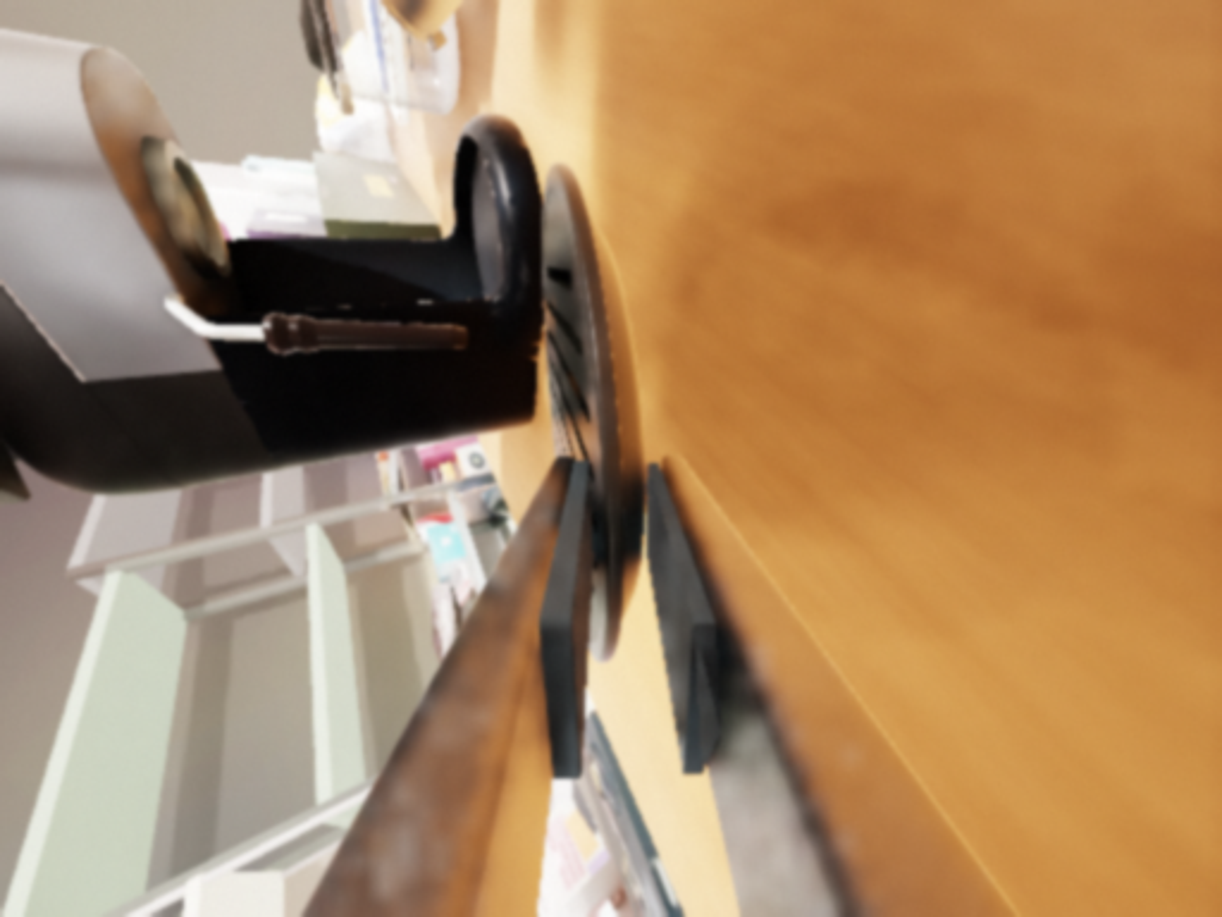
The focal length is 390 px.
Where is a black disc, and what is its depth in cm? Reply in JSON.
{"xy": [607, 390], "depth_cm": 5.4}
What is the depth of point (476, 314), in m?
0.257
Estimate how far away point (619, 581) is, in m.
0.062
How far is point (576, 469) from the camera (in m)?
0.070
